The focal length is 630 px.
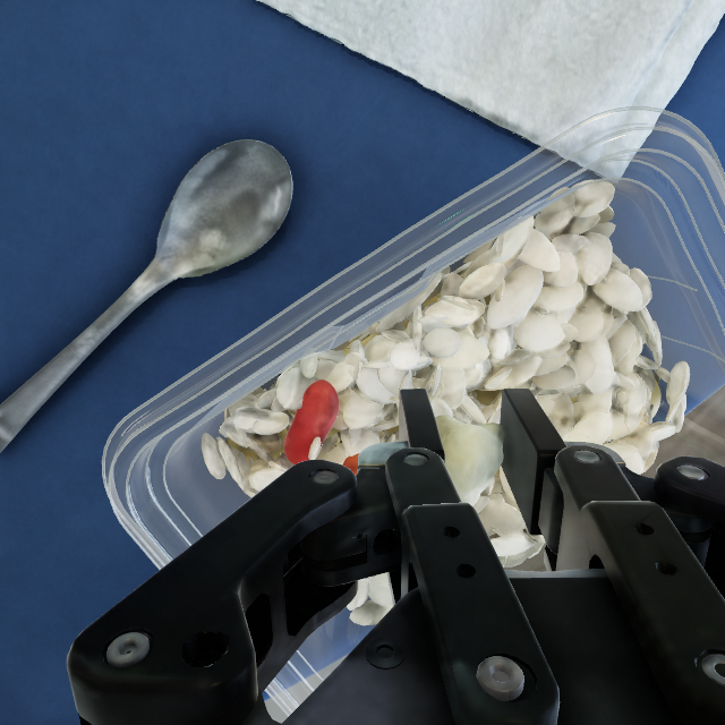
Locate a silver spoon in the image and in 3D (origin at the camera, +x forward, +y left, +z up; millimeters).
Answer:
(190, 233), at (220, 60, 45)

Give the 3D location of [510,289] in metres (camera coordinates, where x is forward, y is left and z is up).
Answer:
(0.187, -0.044, 0.022)

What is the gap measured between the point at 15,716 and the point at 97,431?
154 mm

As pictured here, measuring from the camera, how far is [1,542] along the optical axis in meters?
0.26

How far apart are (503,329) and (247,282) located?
0.09 meters

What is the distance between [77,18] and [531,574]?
0.696 feet

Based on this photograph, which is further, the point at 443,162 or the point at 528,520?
the point at 443,162

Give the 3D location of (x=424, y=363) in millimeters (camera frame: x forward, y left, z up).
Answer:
(190, -19, 0)

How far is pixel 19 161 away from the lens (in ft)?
0.70

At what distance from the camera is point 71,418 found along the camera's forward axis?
0.798ft

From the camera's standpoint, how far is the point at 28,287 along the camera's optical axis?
0.747 ft

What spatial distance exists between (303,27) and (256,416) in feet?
0.41

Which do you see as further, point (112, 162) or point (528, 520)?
point (112, 162)

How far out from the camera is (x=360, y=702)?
75 millimetres

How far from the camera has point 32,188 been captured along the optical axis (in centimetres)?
21.7

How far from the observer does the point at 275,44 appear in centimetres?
20.3

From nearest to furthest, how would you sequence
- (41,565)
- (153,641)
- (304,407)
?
(153,641)
(304,407)
(41,565)

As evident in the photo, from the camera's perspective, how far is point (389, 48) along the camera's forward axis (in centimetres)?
20.0
